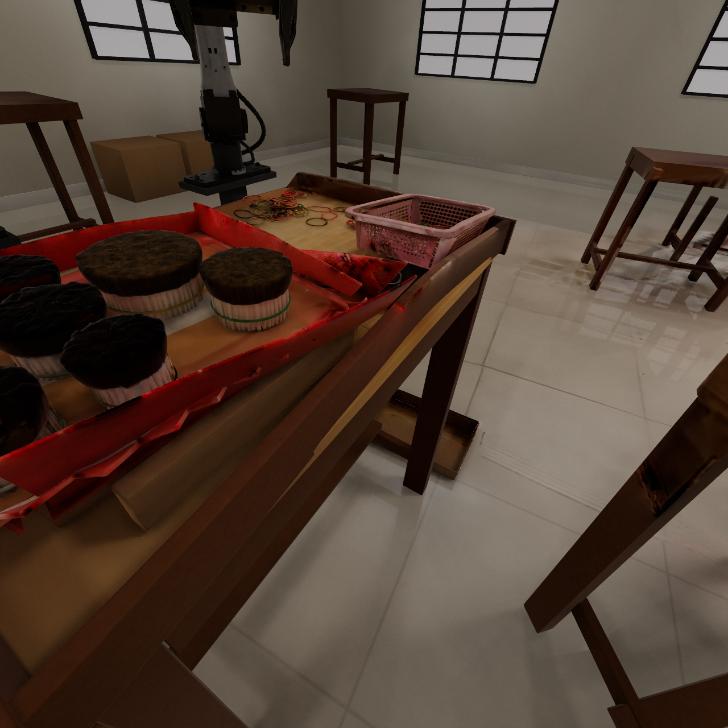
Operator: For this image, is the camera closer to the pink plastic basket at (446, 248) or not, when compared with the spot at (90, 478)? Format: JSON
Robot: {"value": false}
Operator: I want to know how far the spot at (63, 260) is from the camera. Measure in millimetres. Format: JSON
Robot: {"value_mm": 347}
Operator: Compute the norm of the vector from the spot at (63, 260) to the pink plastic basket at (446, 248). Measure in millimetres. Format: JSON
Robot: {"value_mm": 406}
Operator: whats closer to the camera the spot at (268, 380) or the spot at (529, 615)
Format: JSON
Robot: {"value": "spot at (268, 380)"}
